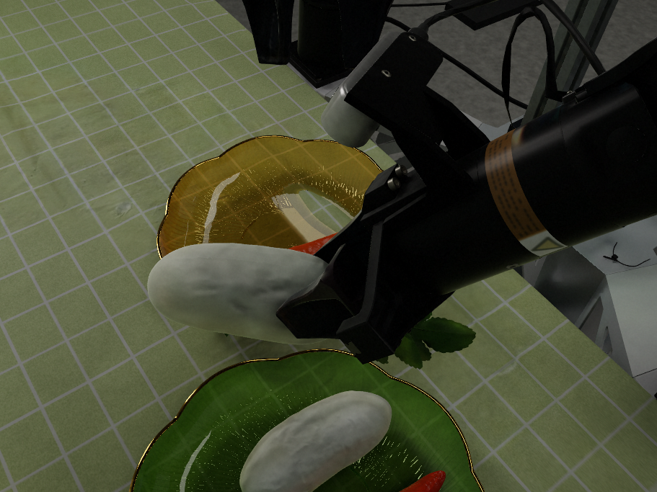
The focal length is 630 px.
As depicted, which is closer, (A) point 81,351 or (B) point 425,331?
(B) point 425,331

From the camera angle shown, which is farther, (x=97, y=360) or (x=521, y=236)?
(x=97, y=360)

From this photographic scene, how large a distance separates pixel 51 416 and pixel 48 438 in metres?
0.02

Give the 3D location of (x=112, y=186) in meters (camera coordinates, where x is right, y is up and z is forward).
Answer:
(-0.228, 0.063, 0.662)

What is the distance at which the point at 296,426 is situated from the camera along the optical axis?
45.2 cm

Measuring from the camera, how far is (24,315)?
55.8cm

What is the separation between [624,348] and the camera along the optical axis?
0.61m

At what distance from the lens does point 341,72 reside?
81.5 cm

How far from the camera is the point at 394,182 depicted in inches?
11.72

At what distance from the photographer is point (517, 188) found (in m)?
0.26

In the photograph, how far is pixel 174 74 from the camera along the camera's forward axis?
31.02 inches

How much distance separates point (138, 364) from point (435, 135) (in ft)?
1.17

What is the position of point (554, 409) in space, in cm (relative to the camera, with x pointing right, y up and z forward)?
(19.1, -13.8, 53.4)

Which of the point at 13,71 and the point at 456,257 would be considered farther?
the point at 13,71

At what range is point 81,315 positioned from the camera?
56.2cm

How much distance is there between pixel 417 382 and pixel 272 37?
1.015ft

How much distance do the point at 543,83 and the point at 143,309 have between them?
1.455 feet
